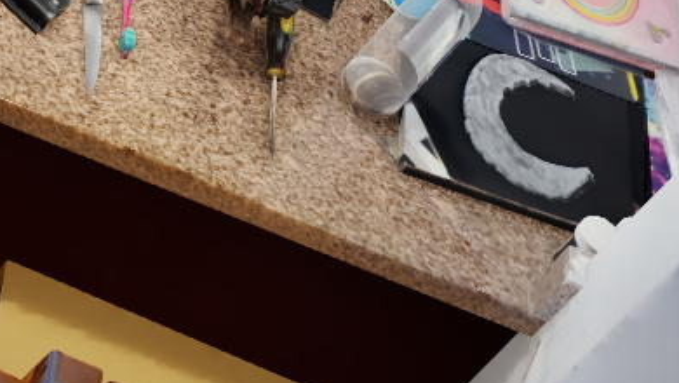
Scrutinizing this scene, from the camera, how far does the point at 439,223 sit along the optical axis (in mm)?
4221

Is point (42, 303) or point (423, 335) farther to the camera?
point (423, 335)

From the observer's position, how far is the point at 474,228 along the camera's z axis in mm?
4243

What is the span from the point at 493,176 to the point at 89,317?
440mm

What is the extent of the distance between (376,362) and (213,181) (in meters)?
0.591

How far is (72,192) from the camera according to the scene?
14.542 feet

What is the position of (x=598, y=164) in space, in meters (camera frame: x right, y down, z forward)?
(0.270, -0.028, 4.373)

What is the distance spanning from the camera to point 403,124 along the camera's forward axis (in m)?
4.259

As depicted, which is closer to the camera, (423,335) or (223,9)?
(223,9)

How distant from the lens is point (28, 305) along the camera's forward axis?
4160 mm

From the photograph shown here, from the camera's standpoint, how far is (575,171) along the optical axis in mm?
4341

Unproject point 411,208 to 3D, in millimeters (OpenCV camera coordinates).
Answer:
(73, 17, 4213)

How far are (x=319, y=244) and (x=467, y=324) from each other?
45.2 centimetres

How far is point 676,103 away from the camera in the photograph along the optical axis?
4472 mm

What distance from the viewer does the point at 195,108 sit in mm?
4134

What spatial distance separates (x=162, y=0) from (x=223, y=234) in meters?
0.365

